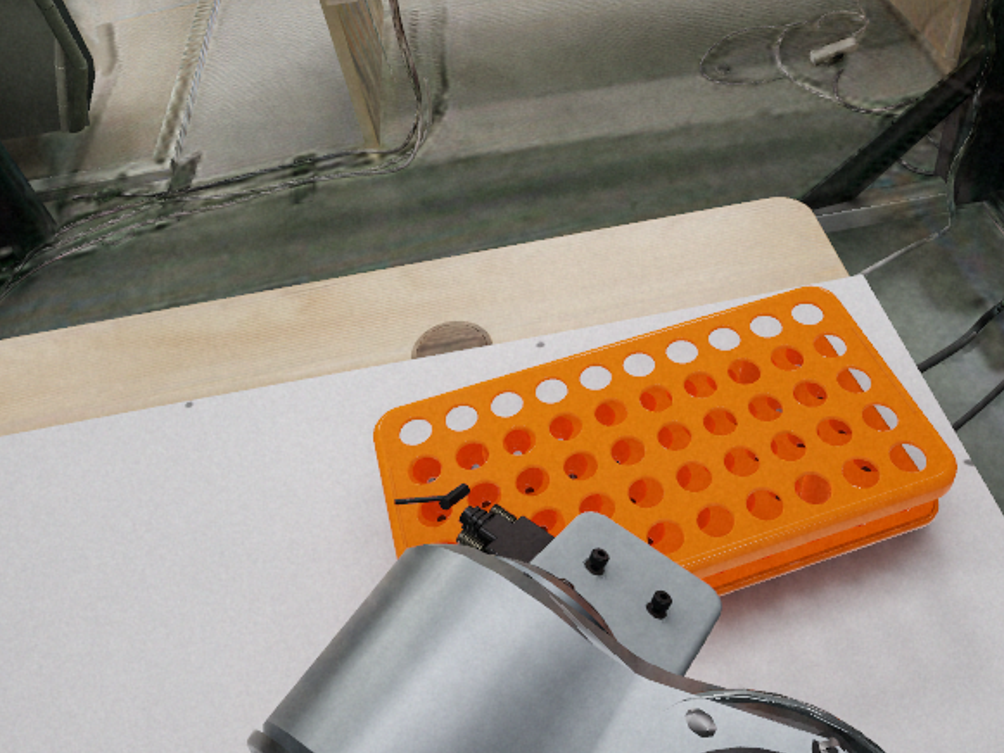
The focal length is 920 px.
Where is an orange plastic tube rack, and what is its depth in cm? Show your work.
Position in the image: (669, 453)
Opposite edges: (395, 549), (910, 397)
Size in the image = sqrt((910 - 395)^2 + (549 - 397)^2) = 537 px
Physical size: about 23.7 cm
Depth = focal length * physical size / size in the image = 920 * 23.7 / 537 = 40.6 cm
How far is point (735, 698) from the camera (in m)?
0.137
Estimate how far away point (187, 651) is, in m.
0.419
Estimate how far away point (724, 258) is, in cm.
59.2
